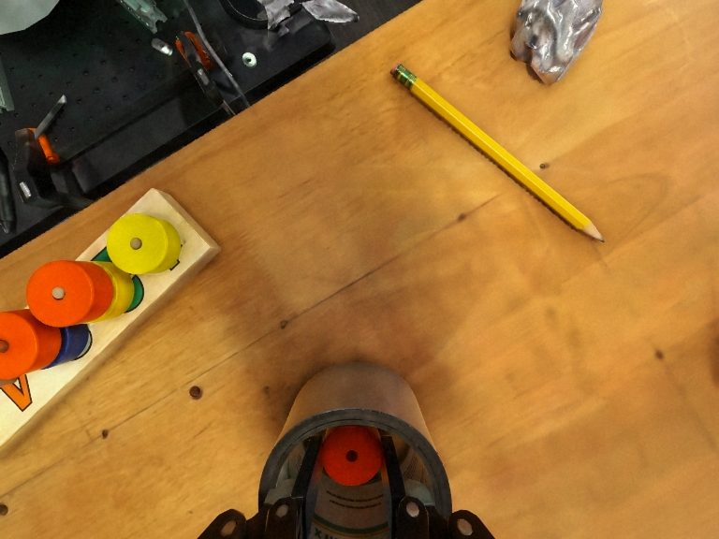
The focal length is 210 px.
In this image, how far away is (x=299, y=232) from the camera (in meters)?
0.146

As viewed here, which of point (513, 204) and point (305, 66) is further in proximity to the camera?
point (305, 66)

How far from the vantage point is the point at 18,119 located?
0.258 m

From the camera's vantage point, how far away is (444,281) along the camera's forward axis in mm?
146

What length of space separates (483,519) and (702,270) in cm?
23.0

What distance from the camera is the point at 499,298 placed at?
0.146 meters

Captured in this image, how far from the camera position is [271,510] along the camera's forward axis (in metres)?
0.085

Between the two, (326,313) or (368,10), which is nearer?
(326,313)

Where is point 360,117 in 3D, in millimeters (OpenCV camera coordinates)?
(1, -105, 146)

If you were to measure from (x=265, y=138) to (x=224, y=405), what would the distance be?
0.188 meters

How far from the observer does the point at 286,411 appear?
14.7 cm

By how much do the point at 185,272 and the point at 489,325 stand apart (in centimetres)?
20.4

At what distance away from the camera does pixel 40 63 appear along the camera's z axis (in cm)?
25.8

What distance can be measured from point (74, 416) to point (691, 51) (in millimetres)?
496

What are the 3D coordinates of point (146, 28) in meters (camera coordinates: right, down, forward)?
(-0.260, -0.294, 0.258)

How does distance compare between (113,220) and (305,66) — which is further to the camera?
(305,66)

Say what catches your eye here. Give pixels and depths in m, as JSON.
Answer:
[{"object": "yellow ring", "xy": [154, 229], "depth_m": 0.123}, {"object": "orange ring", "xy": [82, 293], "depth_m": 0.112}, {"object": "yellow pencil", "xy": [416, 88], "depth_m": 0.139}]

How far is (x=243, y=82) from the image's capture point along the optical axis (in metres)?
0.275
